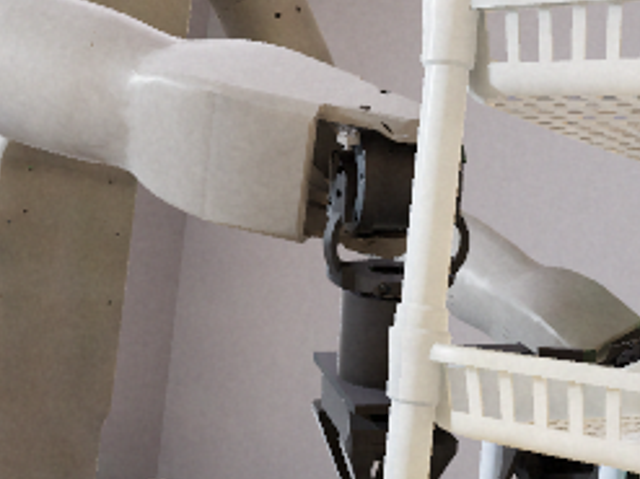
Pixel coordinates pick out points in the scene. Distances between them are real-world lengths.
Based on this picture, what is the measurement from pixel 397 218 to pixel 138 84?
175 mm

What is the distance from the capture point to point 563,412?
22.92 inches

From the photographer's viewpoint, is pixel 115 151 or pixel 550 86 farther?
pixel 115 151

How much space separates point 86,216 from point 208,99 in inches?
23.12

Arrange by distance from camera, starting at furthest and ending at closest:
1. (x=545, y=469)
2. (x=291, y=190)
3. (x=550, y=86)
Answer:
(x=545, y=469) > (x=291, y=190) > (x=550, y=86)

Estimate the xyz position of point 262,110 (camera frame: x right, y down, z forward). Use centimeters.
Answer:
(-3.2, -7.4, 61.9)

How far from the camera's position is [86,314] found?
1188mm

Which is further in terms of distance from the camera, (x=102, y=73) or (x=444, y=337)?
(x=102, y=73)

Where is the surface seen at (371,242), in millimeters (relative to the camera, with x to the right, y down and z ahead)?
(31, 1, 665)

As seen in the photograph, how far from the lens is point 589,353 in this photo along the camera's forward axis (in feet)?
3.023

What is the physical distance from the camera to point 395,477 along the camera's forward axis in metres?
0.463

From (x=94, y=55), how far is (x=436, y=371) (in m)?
0.325

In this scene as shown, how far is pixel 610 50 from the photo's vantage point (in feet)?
1.401

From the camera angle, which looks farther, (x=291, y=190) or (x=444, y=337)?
(x=291, y=190)

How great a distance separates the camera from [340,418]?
2.142 feet

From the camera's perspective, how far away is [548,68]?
1.458 feet

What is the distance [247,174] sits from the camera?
0.641 meters

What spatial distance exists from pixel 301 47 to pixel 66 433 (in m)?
0.534

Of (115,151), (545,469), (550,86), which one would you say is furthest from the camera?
(545,469)

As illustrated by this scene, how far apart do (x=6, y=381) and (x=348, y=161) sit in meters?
0.631

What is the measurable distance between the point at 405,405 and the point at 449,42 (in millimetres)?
154

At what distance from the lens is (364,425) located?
63.3 centimetres

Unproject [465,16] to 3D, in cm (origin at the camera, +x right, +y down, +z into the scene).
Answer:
(6.1, -9.4, 46.3)
